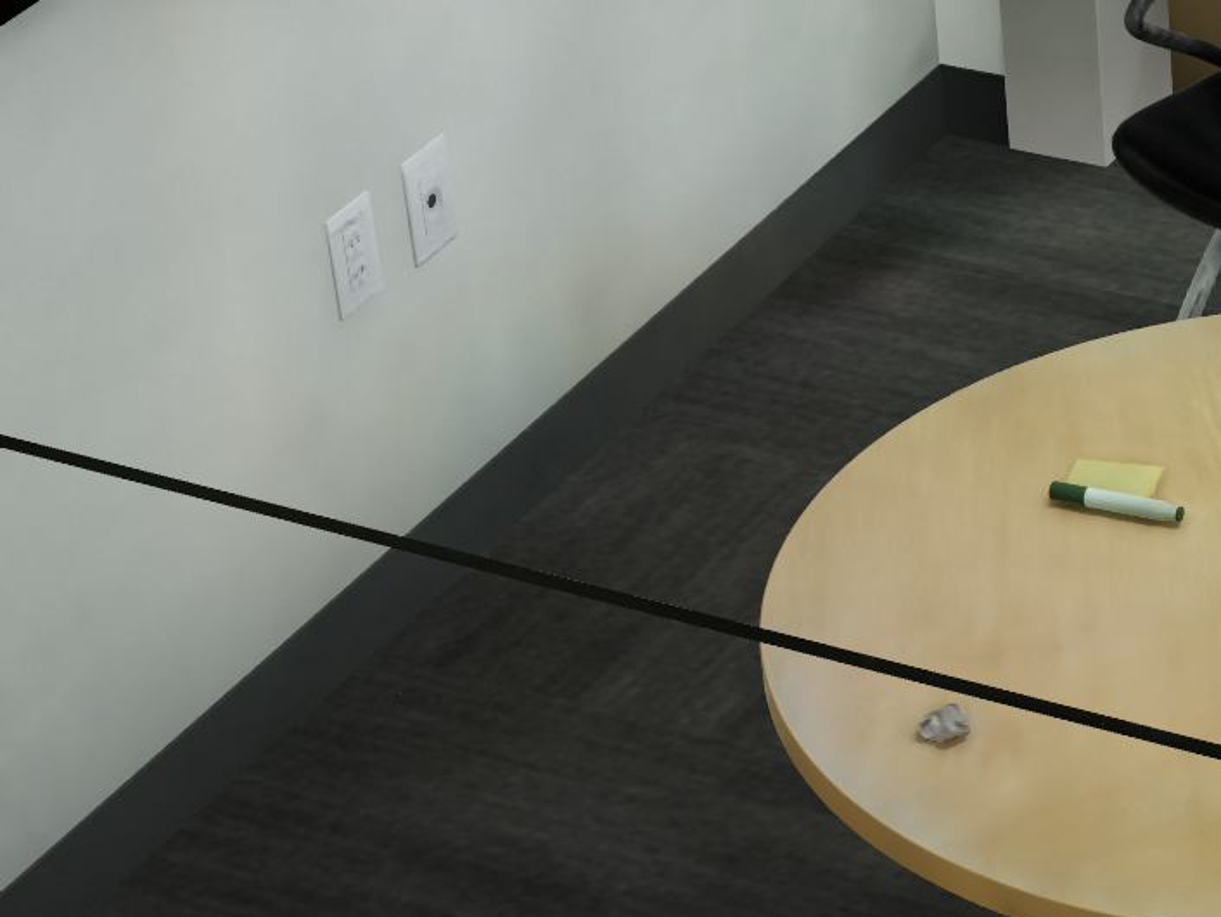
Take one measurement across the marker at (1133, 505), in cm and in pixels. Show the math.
Physical size ≈ 11.9 cm
Endpoints: (1049, 489), (1184, 515)
Size in the image = √((1184 − 1049)² + (515 − 489)²) = 137 px
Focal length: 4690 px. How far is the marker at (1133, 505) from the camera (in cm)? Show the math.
Distance from the camera = focal length × physical size / size in the image = 4690 × 11.9 / 137 = 407.4 cm
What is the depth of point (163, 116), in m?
4.592
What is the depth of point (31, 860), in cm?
465.5
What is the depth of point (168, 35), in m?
4.573
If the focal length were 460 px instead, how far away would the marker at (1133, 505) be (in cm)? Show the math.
Distance from the camera = focal length × physical size / size in the image = 460 × 11.9 / 137 = 40.0 cm
